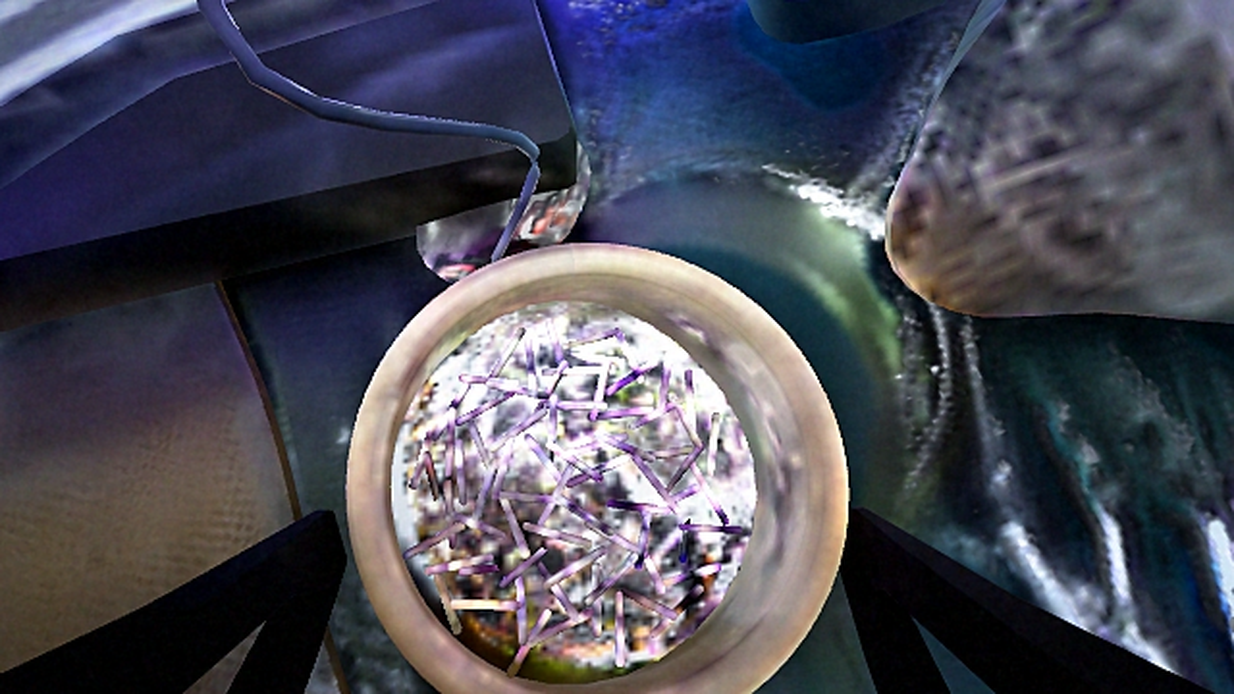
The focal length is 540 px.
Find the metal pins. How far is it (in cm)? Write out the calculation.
Pixel: (695, 534)
Edge pixels: (439, 364), (699, 624)
Apparent size = √((699 - 439)² + (624 - 364)²) = 368 px
Physical size ≈ 7.3 cm
Depth = focal length × physical size / apparent size = 540 × 7.3 / 368 = 10.7 cm
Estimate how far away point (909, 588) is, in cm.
8.4
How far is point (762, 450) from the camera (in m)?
0.12
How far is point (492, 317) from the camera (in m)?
0.12
